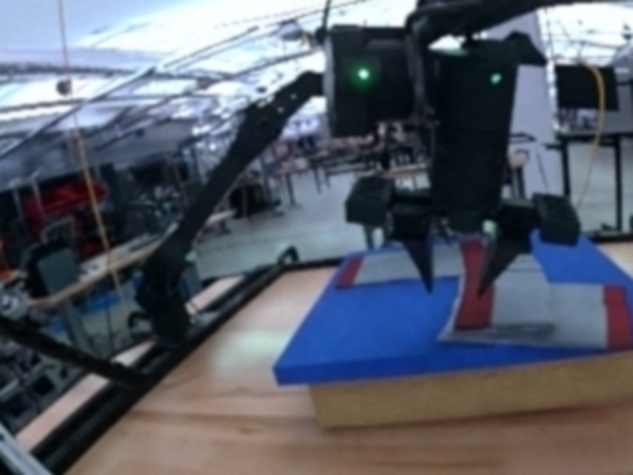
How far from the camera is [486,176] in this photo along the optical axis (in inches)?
11.78

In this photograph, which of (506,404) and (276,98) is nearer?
(506,404)

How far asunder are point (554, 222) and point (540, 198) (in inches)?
1.44

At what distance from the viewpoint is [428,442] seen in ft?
1.167

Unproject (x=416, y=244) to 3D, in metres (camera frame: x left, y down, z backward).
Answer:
(-0.075, 0.005, -0.340)

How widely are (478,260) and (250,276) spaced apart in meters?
0.584

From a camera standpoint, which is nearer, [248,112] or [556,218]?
[556,218]

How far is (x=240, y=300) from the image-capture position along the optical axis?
33.08 inches

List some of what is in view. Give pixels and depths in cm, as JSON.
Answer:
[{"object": "board", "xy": [338, 354], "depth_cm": 38.5}]

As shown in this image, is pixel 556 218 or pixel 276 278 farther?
pixel 276 278

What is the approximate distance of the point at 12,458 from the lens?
0.331 meters

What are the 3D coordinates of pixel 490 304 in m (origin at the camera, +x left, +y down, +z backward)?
(-0.154, 0.057, -0.382)

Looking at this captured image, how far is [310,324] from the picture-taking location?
18.43 inches

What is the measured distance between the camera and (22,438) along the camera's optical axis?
1.724 feet

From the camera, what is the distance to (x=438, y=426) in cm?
37.4

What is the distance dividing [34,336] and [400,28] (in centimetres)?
45.9

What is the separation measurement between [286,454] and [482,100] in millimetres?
338

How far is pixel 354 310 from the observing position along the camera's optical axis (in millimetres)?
479
